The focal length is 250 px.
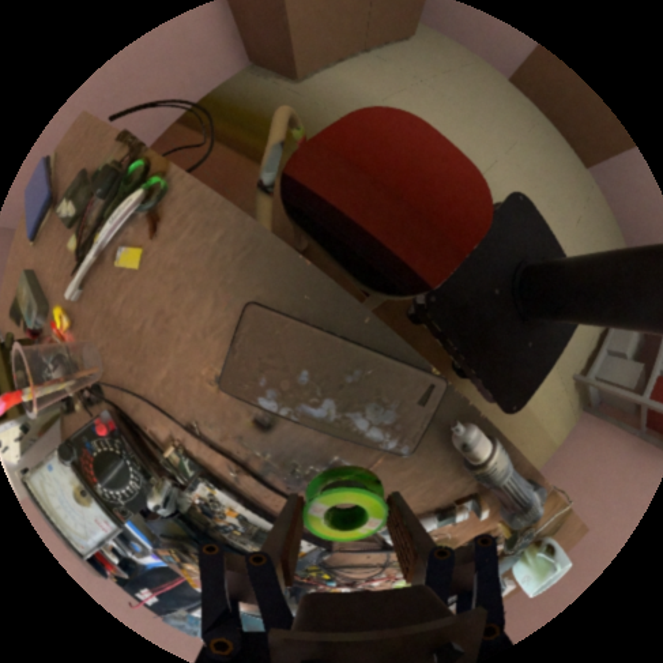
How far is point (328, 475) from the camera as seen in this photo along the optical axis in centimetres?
12.4

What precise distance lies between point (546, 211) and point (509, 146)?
0.406 m

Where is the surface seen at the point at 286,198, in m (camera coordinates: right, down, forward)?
(-0.080, -0.236, 0.387)

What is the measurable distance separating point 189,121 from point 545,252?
65.35 inches

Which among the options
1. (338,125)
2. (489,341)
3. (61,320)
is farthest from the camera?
(489,341)

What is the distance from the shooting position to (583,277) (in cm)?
29.0

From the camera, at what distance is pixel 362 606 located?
0.066 feet

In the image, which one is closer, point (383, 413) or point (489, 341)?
point (383, 413)

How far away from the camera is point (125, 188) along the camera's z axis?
14.3cm

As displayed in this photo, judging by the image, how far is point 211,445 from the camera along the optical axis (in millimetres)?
175

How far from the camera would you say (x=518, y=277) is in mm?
505

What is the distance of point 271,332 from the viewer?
165mm

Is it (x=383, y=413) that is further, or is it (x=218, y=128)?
(x=218, y=128)

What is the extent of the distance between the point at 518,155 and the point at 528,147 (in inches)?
6.69

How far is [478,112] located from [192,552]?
5.954 ft

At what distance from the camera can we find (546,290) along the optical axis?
1.327 feet

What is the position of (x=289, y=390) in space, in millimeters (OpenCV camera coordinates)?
(-30, 41, 168)
